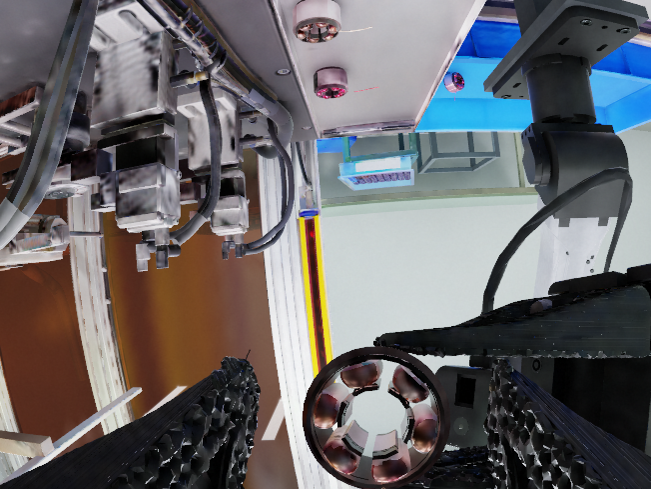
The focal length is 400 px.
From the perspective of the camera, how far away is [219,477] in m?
0.075

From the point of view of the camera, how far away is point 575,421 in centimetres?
5.4

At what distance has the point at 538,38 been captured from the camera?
284mm

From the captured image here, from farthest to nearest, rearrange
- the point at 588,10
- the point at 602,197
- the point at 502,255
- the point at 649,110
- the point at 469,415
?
the point at 649,110
the point at 602,197
the point at 588,10
the point at 502,255
the point at 469,415

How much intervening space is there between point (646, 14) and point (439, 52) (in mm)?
199

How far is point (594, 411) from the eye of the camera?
0.110m

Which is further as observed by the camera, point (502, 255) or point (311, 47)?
point (311, 47)

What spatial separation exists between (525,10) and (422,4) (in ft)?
0.449

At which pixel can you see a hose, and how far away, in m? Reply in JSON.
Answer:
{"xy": [57, 124], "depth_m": 0.098}

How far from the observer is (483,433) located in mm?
165

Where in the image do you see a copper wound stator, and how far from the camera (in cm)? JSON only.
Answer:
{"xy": [341, 448], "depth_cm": 8.3}

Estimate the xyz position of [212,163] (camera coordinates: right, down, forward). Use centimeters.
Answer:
(-7.8, -5.6, 26.9)

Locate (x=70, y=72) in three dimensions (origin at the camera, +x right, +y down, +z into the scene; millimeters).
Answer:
(-75, -51, 95)

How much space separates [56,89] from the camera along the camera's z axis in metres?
0.095

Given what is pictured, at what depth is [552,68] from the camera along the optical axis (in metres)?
0.296

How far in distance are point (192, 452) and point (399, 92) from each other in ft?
1.576

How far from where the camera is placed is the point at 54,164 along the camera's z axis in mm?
101

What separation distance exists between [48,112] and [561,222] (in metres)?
0.349

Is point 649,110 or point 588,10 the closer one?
point 588,10
